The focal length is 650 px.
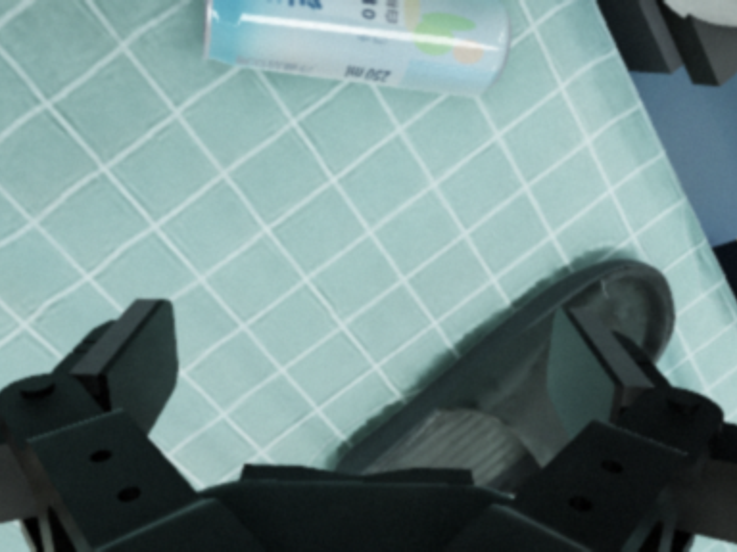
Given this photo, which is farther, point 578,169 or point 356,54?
point 578,169

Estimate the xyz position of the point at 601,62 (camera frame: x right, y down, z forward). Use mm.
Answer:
(140, -128, 390)

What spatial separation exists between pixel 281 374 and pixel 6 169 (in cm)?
18.9

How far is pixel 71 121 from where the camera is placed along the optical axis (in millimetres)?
327

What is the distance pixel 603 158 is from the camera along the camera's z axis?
41.2 cm

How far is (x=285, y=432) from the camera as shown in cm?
41.9

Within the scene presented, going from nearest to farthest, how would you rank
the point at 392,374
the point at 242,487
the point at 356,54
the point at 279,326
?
the point at 242,487 < the point at 356,54 < the point at 279,326 < the point at 392,374

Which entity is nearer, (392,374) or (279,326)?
(279,326)

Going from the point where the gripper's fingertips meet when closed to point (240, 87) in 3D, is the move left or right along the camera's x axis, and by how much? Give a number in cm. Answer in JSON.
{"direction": "left", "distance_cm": 6.6}

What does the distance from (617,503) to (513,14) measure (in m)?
0.346

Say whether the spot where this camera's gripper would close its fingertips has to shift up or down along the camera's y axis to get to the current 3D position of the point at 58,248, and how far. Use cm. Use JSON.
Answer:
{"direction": "up", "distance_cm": 2.8}

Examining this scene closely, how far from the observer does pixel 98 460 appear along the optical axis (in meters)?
0.080

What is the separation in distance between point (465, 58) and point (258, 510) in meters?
0.280

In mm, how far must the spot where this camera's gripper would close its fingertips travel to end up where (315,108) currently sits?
230

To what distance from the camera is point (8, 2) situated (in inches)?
11.97

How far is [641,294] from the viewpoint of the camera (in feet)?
1.425

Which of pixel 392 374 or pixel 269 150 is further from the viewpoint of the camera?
pixel 392 374

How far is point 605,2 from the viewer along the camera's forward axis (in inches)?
16.31

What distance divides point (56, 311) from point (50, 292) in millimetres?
11

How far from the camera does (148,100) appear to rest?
0.333 meters

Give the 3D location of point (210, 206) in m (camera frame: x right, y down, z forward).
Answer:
(-0.088, -0.039, 0.359)

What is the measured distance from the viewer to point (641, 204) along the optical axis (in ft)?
1.413

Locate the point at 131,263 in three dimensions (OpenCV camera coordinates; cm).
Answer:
(-13.1, -0.7, 35.8)

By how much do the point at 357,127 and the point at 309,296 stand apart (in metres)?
0.104

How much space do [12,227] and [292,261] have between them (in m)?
0.148

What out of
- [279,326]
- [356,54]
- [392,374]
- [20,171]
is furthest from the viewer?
[392,374]

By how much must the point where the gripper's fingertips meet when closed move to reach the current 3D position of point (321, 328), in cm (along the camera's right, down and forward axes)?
(-2.8, 2.0, 24.8)
